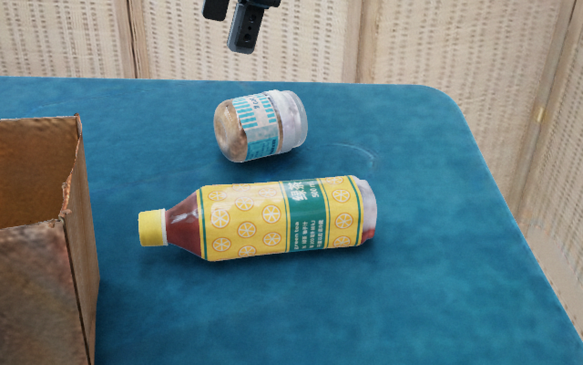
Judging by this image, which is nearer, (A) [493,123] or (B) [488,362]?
(B) [488,362]

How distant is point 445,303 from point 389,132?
29.7cm

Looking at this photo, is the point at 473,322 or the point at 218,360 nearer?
the point at 218,360

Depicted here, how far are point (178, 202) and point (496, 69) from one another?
0.987 metres

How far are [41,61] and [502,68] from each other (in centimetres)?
109.5

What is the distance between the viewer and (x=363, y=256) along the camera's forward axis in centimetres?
54.4

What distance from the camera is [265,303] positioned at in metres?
0.491

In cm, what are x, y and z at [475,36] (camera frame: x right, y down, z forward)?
(39.9, -31.4, 130.9)

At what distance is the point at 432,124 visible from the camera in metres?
0.768

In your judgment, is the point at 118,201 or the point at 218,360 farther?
the point at 118,201

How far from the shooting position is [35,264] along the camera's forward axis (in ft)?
1.106

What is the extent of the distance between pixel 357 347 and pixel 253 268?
0.120 metres

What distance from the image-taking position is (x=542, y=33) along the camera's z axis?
1.333 metres

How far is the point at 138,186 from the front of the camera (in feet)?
2.067

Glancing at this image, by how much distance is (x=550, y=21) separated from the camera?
132.1 cm

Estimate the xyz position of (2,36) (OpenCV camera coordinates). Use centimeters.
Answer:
(-70.2, -35.3, 146.9)

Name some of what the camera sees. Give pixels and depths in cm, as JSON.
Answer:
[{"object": "yellow tea bottle", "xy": [219, 219], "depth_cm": 49.9}]

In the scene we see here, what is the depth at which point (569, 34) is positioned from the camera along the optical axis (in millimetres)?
1312
